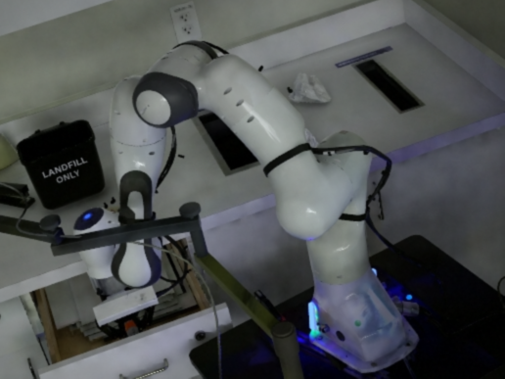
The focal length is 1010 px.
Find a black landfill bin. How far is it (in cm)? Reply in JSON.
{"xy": [52, 165], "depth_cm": 245.1}
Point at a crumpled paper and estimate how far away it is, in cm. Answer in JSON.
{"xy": [306, 94], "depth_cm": 265.5}
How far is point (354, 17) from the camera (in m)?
2.903
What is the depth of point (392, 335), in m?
1.888
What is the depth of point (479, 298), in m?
2.052
